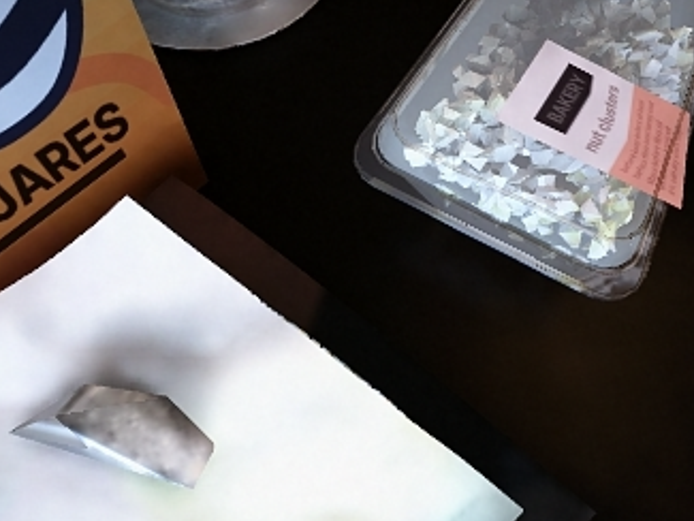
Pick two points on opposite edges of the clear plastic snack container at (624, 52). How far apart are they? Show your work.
Actual size: about 12.0 cm
Opposite edges: (444, 22), (689, 145)
Apparent size = sqrt((689 - 444)^2 + (145 - 22)^2) = 274 px
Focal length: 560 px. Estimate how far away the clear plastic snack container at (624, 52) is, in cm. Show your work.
Distance from the camera = focal length * actual size / apparent size = 560 * 12.0 / 274 = 24.5 cm
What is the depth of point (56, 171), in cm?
23.7
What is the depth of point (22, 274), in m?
0.268
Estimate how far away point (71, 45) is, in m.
0.201
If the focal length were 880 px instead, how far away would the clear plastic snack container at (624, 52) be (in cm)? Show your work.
Distance from the camera = focal length * actual size / apparent size = 880 * 12.0 / 274 = 38.5 cm
